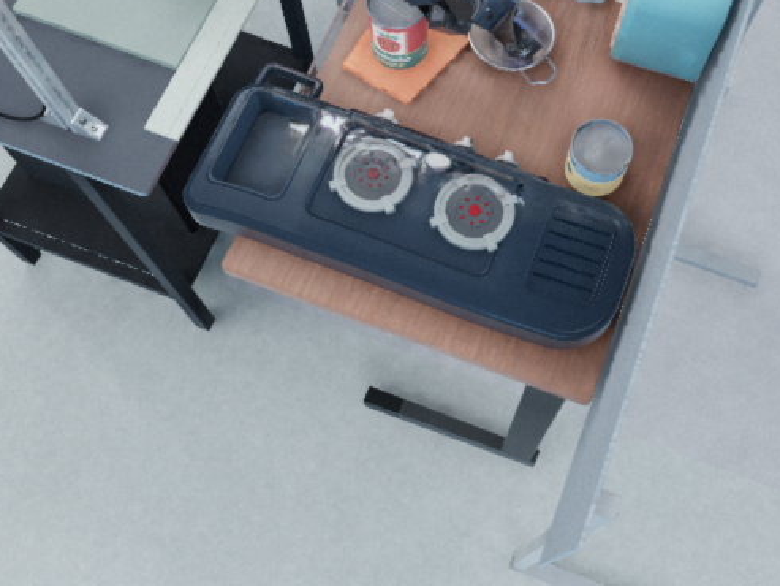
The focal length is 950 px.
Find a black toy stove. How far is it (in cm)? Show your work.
Pixel: (378, 198)
Edge pixels: (212, 134), (626, 284)
Apparent span = √((626 − 212)² + (284 − 134)²) = 440 px
True span ≈ 44.9 cm
Distance = focal length × true span ÷ apparent span = 950 × 44.9 ÷ 440 = 96.9 cm
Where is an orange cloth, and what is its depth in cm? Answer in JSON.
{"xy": [366, 67], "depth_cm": 105.7}
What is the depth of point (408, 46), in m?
1.020
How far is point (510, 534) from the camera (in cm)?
154.4
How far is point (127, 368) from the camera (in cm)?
160.8
